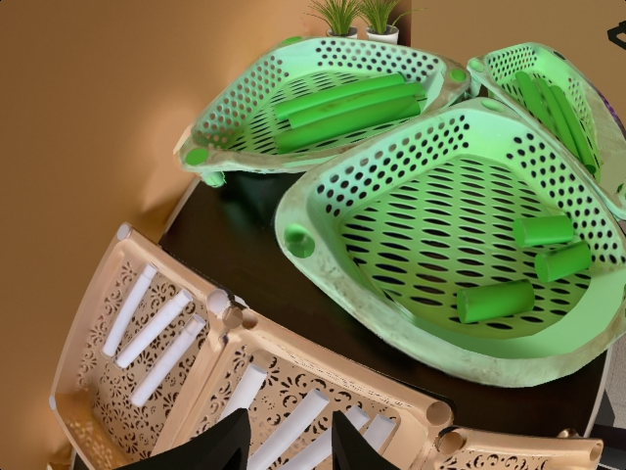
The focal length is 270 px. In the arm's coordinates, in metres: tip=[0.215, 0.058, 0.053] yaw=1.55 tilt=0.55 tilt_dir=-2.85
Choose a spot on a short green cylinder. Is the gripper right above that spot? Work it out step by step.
Short green cylinder: pixel (512, 302)
Going straight down, the gripper lands at: (333, 382)
Offset right in the picture ≈ 0.163 m
Offset up in the picture ≈ 0.052 m
Picture right, in the arm's axes = (cos(yaw), sin(yaw)) = (cos(1.55), sin(1.55)) = (0.021, 1.000)
Picture up, in the arm's axes = (-sin(yaw), cos(yaw)) = (-1.000, 0.021)
Move = offset right × picture right + offset up × picture up = 0.163 × (0.021, 1.000) + 0.052 × (-1.000, 0.021) = (-0.049, 0.164) m
New position = tip + move = (0.215, 0.058) + (-0.049, 0.164) = (0.166, 0.222) m
Distance to move = √((-0.049)² + 0.164²) = 0.171 m
Lined up (within 0.02 m)? 0.171 ≥ 0.02, so no
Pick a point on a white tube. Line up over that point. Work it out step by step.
White tube: pixel (140, 391)
Going straight down, the gripper lands at: (333, 382)
Offset right in the picture ≈ -0.204 m
Offset up in the picture ≈ -0.036 m
Picture right, in the arm's axes = (cos(yaw), sin(yaw)) = (cos(1.55), sin(1.55)) = (0.021, 1.000)
Picture up, in the arm's axes = (-sin(yaw), cos(yaw)) = (-1.000, 0.021)
Move = offset right × picture right + offset up × picture up = -0.204 × (0.021, 1.000) + (-0.036) × (-1.000, 0.021) = (0.032, -0.205) m
New position = tip + move = (0.215, 0.058) + (0.032, -0.205) = (0.247, -0.147) m
Distance to move = √(0.032² + (-0.205)²) = 0.207 m
Lined up already (within 0.02 m)? 0.207 ≥ 0.02, so no
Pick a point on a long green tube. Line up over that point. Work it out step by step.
Long green tube: pixel (389, 114)
Going straight down, the gripper lands at: (333, 382)
Offset right in the picture ≈ 0.081 m
Offset up in the picture ≈ 0.291 m
Picture right, in the arm's axes = (cos(yaw), sin(yaw)) = (cos(1.55), sin(1.55)) = (0.021, 1.000)
Picture up, in the arm's axes = (-sin(yaw), cos(yaw)) = (-1.000, 0.021)
Move = offset right × picture right + offset up × picture up = 0.081 × (0.021, 1.000) + 0.291 × (-1.000, 0.021) = (-0.289, 0.087) m
New position = tip + move = (0.215, 0.058) + (-0.289, 0.087) = (-0.074, 0.145) m
Distance to move = √((-0.289)² + 0.087²) = 0.302 m
Lined up already (within 0.02 m)? 0.302 ≥ 0.02, so no
